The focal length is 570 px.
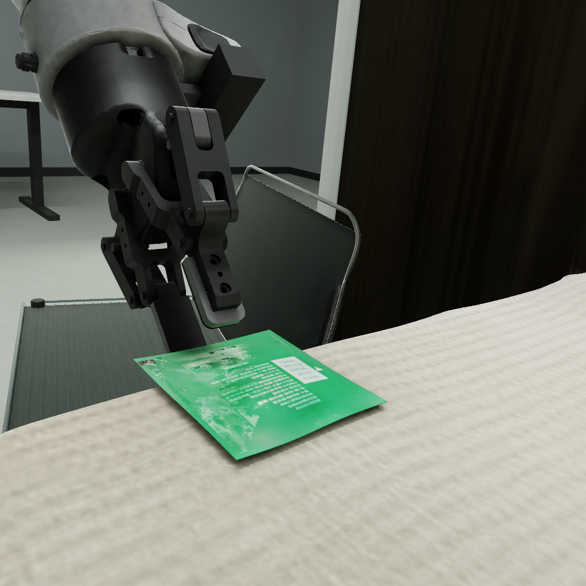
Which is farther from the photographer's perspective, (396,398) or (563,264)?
(563,264)

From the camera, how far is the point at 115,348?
3.115 feet

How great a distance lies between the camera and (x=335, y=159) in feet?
3.361

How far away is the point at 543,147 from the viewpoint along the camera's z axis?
70.3 cm

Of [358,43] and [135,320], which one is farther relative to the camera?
[135,320]

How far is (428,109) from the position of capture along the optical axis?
84.5cm

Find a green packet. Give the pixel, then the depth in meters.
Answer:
(253,403), 0.252 meters

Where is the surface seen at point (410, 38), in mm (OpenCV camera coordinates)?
(177, -384, 863)

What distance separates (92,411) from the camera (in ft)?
0.799

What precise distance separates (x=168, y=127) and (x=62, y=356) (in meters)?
0.720

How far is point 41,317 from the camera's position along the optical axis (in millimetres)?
1044

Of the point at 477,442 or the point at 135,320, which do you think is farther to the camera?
the point at 135,320

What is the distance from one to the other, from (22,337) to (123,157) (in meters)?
0.732

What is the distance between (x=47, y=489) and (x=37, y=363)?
75.0cm

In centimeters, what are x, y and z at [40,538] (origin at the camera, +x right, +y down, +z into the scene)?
(-7.7, 7.5, 17.5)

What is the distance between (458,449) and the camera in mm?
242

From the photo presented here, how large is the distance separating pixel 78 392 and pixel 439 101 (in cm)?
66.4

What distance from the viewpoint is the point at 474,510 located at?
206 millimetres
